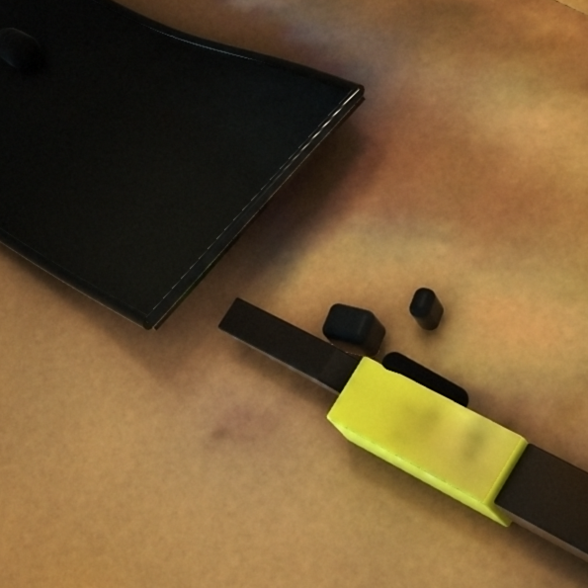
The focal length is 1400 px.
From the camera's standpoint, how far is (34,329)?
50.6cm

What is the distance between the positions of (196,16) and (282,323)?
0.497 feet

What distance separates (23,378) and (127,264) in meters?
0.060

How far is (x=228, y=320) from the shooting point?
0.455 metres

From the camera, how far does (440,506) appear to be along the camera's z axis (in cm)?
41.7

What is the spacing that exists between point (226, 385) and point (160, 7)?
0.167 metres

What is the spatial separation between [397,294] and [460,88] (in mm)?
78

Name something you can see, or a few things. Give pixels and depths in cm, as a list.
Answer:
- black curved sheet (174, 158): 49.7 cm

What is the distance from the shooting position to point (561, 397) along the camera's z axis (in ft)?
1.366

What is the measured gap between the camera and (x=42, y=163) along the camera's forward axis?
53.0 centimetres

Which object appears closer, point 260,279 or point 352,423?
point 352,423

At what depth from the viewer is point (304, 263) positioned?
0.472 meters

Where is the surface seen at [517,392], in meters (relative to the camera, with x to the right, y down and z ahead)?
(0.068, 0.030, 0.423)

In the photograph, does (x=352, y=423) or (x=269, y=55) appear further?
(x=269, y=55)

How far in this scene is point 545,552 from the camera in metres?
0.399

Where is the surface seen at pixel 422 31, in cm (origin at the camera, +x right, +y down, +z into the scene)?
(4.5, -9.2, 49.3)

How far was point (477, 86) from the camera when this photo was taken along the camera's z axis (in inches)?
18.68

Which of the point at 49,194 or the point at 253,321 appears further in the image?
the point at 49,194
